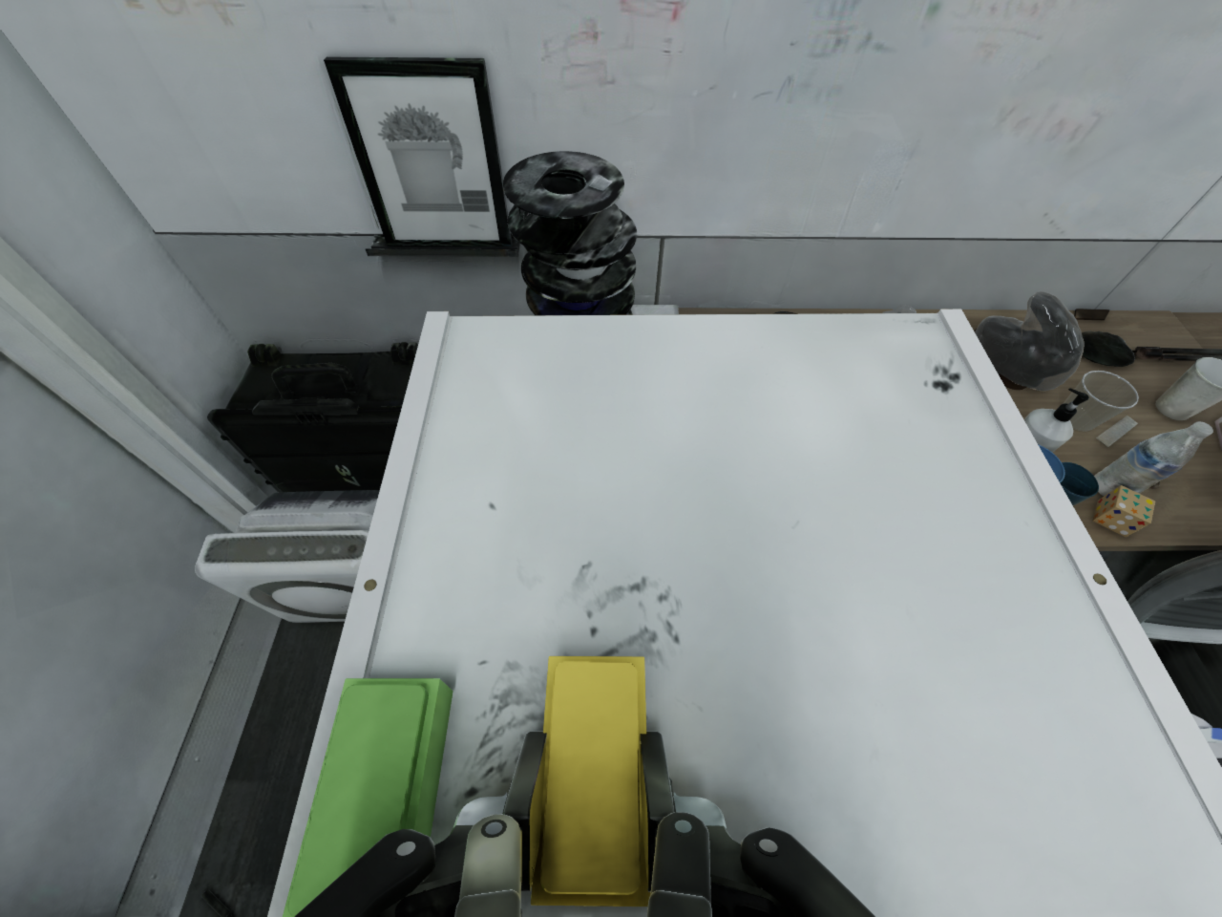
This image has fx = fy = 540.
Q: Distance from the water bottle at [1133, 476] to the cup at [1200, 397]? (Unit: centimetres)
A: 29.5 cm
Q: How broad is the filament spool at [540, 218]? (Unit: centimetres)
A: 16.2 cm
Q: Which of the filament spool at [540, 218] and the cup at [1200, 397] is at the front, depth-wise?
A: The filament spool
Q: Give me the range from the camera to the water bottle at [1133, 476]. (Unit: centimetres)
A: 97.1 cm
